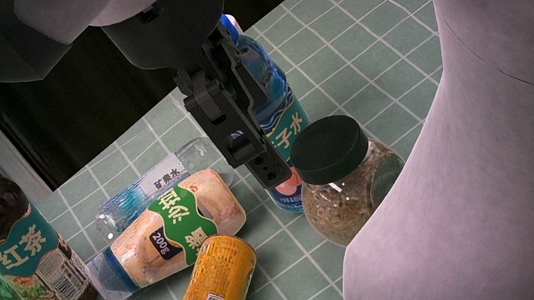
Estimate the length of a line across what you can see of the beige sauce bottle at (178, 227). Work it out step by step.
True size ~ 14.6 cm
Edges: (95, 288), (230, 191)
Apparent size = sqrt((230 - 95)**2 + (288 - 191)**2) = 166 px
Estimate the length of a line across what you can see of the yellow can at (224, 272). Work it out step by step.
True size ~ 4.9 cm
Edges: (195, 263), (250, 280)
Apparent size = sqrt((250 - 195)**2 + (280 - 263)**2) = 58 px
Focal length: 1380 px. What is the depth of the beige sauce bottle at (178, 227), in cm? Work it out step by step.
Depth = focal length * true size / apparent size = 1380 * 14.6 / 166 = 121.4 cm
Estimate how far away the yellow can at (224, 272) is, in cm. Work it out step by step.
Depth = focal length * true size / apparent size = 1380 * 4.9 / 58 = 116.6 cm
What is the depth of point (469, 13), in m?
0.41
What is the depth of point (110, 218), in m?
1.26
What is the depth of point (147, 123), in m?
1.44
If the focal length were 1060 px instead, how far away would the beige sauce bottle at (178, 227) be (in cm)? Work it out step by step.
Depth = focal length * true size / apparent size = 1060 * 14.6 / 166 = 93.2 cm
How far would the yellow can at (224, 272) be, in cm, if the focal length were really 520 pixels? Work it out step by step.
Depth = focal length * true size / apparent size = 520 * 4.9 / 58 = 43.9 cm
